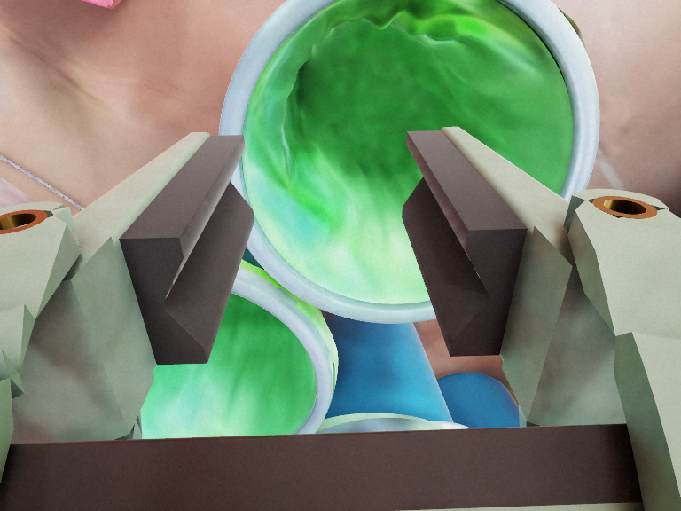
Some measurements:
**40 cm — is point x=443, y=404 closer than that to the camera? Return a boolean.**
false

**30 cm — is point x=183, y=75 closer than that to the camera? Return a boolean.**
false

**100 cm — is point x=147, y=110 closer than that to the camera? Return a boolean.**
true

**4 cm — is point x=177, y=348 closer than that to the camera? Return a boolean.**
false

